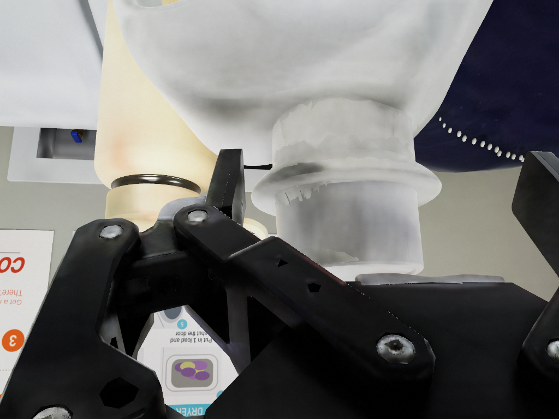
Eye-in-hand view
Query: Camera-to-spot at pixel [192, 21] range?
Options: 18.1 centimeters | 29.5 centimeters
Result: 18.1 centimeters
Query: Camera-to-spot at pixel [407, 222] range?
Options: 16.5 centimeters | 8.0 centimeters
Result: 16.5 centimeters
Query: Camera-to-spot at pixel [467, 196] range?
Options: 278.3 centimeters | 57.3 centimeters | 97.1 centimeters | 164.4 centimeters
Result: 97.1 centimeters
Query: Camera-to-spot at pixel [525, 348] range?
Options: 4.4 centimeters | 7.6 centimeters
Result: 7.6 centimeters
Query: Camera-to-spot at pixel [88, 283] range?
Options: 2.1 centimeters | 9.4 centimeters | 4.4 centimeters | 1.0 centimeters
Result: 9.4 centimeters
